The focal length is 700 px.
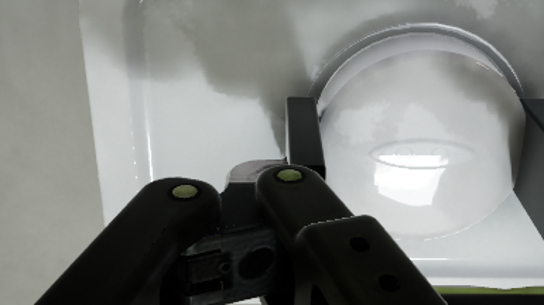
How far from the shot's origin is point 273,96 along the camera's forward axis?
16.9 cm

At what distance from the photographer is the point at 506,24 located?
6.29 inches

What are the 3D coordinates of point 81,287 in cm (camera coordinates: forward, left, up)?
(9.5, 2.6, -1.8)

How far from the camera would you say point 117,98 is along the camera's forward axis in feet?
0.552

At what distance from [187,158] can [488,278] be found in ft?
0.287

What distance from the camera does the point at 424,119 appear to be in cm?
15.7

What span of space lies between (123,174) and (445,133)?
0.080 metres

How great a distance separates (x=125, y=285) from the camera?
95mm

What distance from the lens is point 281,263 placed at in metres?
0.124

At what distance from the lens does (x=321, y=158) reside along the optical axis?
0.438 ft

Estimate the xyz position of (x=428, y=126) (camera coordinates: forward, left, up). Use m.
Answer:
(0.158, -0.036, 0.006)

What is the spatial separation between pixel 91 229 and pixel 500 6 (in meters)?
0.194

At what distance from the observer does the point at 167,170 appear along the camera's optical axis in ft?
0.587

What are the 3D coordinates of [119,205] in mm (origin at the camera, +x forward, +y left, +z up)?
(182, 40, -14)

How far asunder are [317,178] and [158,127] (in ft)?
0.210

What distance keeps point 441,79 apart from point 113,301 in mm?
92

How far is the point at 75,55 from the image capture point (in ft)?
0.837

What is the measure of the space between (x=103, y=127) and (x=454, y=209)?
88mm
